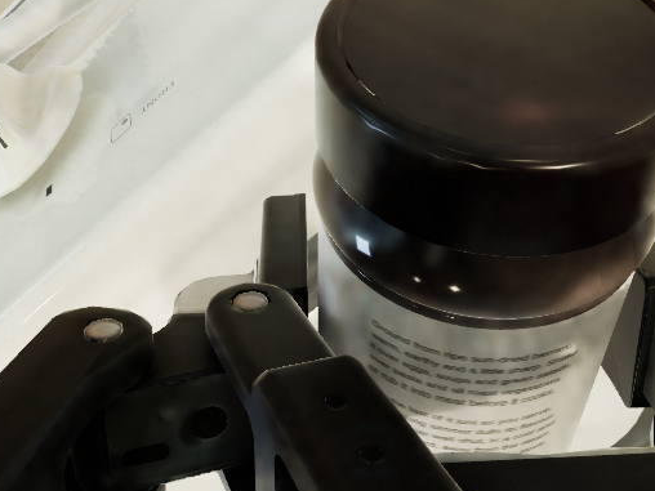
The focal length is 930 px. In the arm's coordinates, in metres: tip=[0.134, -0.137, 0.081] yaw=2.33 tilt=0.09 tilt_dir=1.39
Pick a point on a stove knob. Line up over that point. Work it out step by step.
Stove knob: pixel (14, 129)
Spot straight below the gripper: (362, 69)
Offset right in the picture ≈ -0.108 m
Offset up in the picture ≈ -0.034 m
Picture right, in the arm's axes = (cos(yaw), sin(yaw)) = (cos(2.33), sin(2.33)) = (-0.688, 0.725)
Picture up, in the arm's axes = (-sin(yaw), cos(yaw)) = (-0.725, -0.688)
Move = offset right · picture right + offset up · picture up = -0.108 · (-0.688, 0.725) + (-0.034) · (-0.725, -0.688) = (0.099, -0.055) m
Target = tip + move = (0.134, -0.137) + (0.099, -0.055) = (0.233, -0.192) m
Length of the move = √(0.099² + (-0.055)²) = 0.113 m
Lined up to begin with (within 0.02 m)? 0.113 ≥ 0.02, so no
